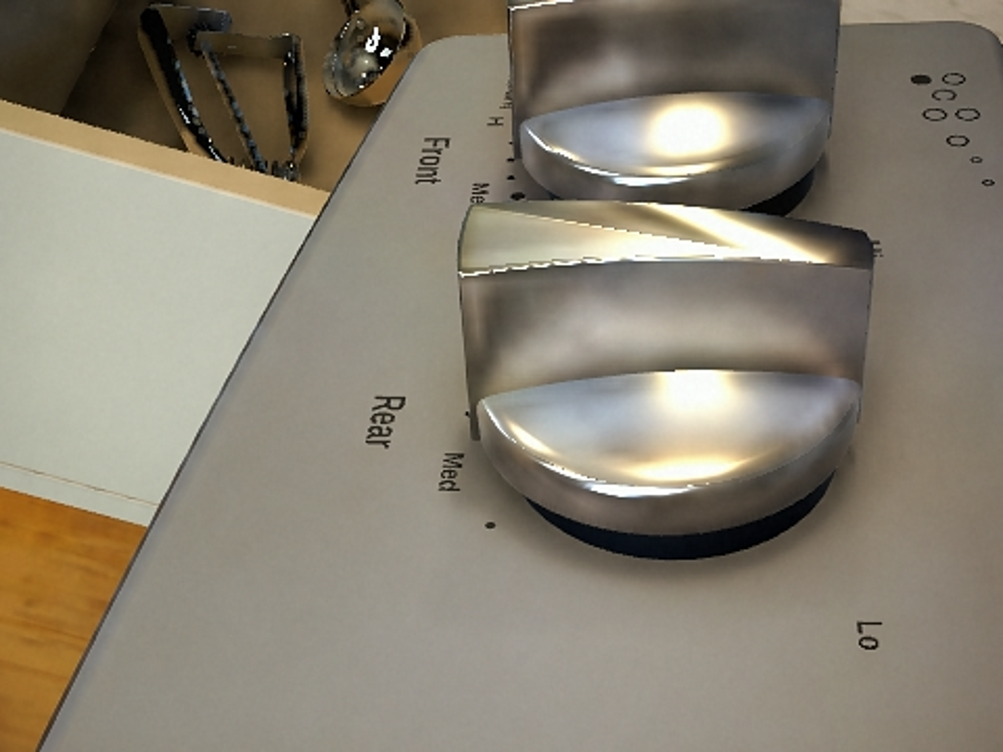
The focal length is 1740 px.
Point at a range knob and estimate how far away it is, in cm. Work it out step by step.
Location: (717, 402)
Edges: (465, 365), (862, 397)
Size in pixels = √((862 − 465)² + (397 − 365)²) = 398 px
Physical size ≈ 5.2 cm
Distance from the camera = focal length × physical size ÷ size in pixels = 1740 × 5.2 ÷ 398 = 22.7 cm
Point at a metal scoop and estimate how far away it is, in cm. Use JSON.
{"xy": [159, 30], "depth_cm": 62.4}
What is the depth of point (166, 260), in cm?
42.8
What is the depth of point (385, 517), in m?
0.24
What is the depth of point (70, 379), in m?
0.46
